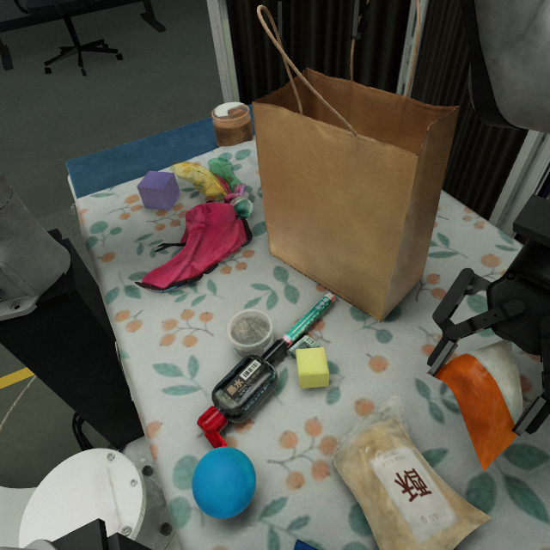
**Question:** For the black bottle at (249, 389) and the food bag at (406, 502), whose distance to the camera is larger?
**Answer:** The black bottle.

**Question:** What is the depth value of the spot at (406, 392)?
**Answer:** 47 cm.

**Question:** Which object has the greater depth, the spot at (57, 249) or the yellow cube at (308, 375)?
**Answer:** The spot at (57, 249).

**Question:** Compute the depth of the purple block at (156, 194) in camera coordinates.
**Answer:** 71 cm.

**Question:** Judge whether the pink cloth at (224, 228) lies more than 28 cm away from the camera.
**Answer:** Yep.

